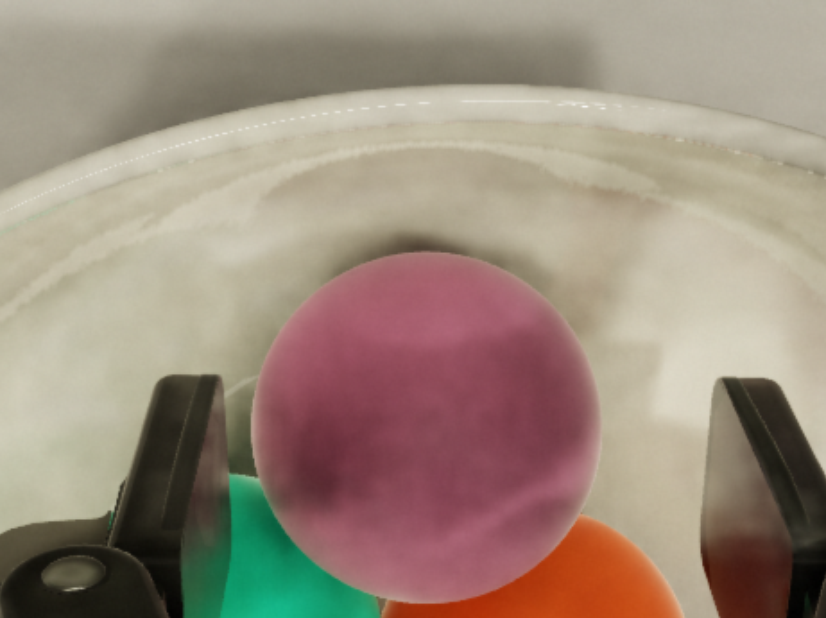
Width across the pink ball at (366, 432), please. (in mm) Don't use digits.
Thirty-eight millimetres
